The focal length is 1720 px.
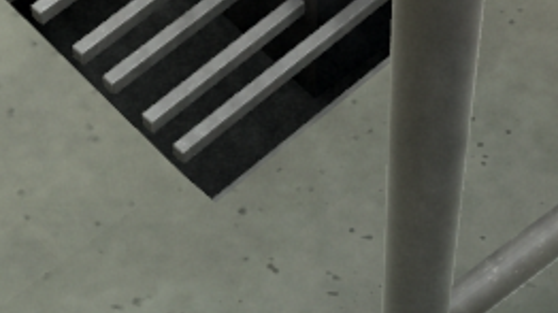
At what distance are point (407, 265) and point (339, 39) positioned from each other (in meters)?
0.452

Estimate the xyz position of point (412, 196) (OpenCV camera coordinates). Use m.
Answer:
(0.060, 0.018, 0.770)

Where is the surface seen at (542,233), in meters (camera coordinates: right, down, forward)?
(0.147, 0.043, 0.957)

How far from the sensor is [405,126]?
72.4cm

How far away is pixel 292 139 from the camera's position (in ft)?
3.750

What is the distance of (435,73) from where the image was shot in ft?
2.240

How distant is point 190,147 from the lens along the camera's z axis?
3.758 feet

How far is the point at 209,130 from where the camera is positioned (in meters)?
1.152

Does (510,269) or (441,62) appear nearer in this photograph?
(441,62)

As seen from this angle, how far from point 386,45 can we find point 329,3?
0.123 metres

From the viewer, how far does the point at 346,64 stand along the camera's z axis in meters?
1.292

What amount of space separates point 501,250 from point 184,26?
339 millimetres

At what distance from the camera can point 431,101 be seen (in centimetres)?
70.0

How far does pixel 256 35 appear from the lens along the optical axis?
1.195 meters

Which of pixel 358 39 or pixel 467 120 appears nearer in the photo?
pixel 467 120

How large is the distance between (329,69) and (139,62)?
0.162 metres

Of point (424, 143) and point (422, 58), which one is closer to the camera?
point (422, 58)
